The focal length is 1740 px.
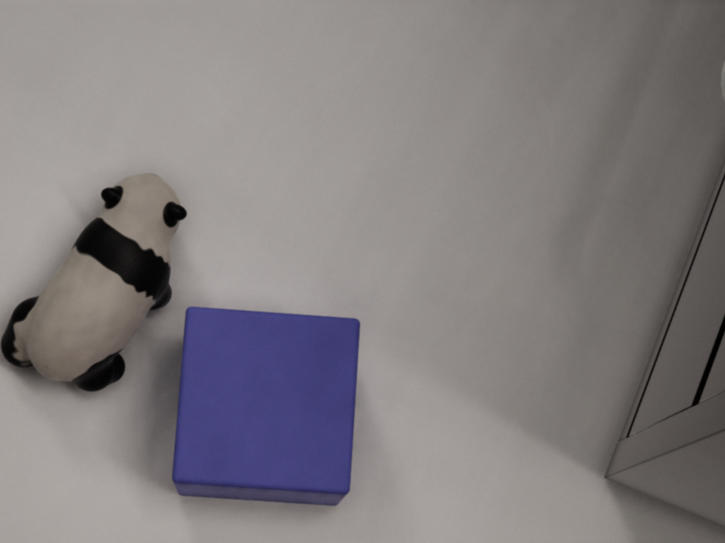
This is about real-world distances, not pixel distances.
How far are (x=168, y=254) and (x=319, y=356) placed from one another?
0.233ft

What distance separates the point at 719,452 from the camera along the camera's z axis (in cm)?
52.0

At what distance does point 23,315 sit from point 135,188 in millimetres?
60

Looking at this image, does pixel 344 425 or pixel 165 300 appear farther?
pixel 165 300

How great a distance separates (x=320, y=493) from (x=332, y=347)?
0.049 metres

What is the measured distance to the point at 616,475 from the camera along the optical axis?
2.065 feet

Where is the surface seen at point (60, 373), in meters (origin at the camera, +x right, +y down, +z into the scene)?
(-0.105, 0.036, 0.607)

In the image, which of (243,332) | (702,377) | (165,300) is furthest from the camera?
(165,300)

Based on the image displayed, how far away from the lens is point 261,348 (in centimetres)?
58.7

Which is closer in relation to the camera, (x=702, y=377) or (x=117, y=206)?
(x=702, y=377)

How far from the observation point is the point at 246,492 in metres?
0.598

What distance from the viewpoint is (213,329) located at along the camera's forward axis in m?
0.587

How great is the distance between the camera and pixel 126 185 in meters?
0.617

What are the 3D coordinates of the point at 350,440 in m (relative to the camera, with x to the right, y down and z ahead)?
(-0.004, 0.057, 0.583)

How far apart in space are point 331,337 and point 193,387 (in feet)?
0.162

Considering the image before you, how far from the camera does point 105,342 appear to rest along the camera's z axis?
60.5cm

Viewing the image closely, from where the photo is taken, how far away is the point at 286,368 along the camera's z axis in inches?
23.07

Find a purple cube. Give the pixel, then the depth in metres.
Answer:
(253, 419), 0.582 metres
